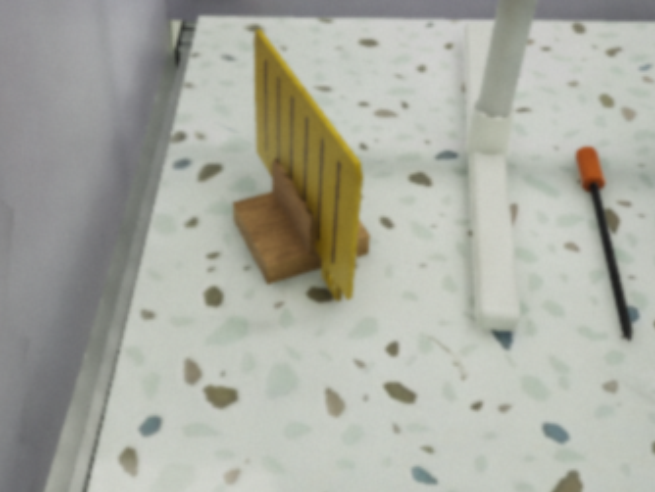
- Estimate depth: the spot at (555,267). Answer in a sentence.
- The distance between the lens and the spot at (555,267) is 635 mm.
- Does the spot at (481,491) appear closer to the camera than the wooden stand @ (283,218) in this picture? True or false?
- True
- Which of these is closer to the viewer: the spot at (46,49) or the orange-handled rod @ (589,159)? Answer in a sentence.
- When the spot at (46,49) and the orange-handled rod @ (589,159) are compared by distance to the camera, the closer is the spot at (46,49).
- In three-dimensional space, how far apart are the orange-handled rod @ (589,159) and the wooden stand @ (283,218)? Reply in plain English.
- Straight-line distance, the orange-handled rod @ (589,159) to the wooden stand @ (283,218): 250 mm.
